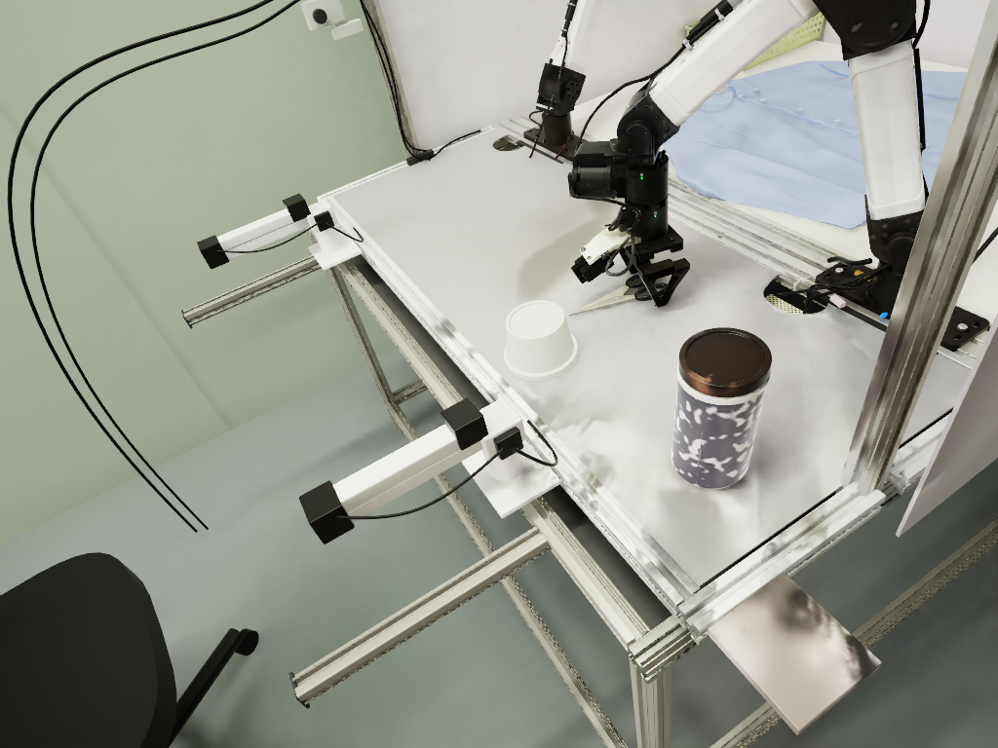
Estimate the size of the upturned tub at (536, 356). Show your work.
Real size ~ 11.3 cm
Edge pixels: (540, 299), (540, 380)
Size in the image = 380 - 299 = 81 px
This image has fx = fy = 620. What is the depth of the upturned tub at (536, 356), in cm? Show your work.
Depth = focal length * real size / size in the image = 620 * 11.3 / 81 = 86.5 cm
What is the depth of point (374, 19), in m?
1.240
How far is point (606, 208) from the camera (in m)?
1.134
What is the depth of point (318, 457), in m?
1.887
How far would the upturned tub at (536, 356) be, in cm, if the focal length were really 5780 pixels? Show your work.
Depth = focal length * real size / size in the image = 5780 * 11.3 / 81 = 806.3 cm
